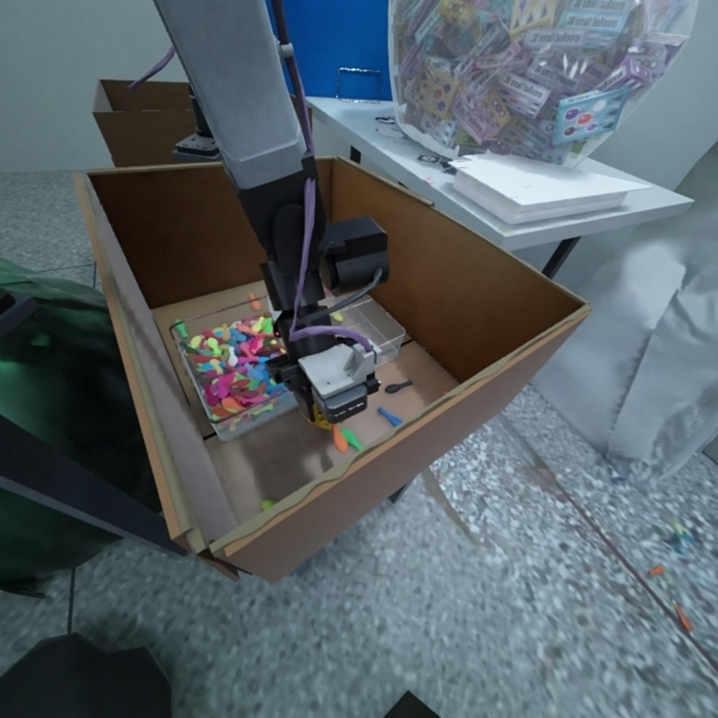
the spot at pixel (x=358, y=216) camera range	54 cm
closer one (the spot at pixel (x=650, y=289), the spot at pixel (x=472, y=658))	The spot at pixel (x=472, y=658)
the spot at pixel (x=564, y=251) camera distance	91 cm
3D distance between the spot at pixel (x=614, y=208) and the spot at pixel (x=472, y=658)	97 cm
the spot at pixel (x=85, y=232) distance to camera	151 cm
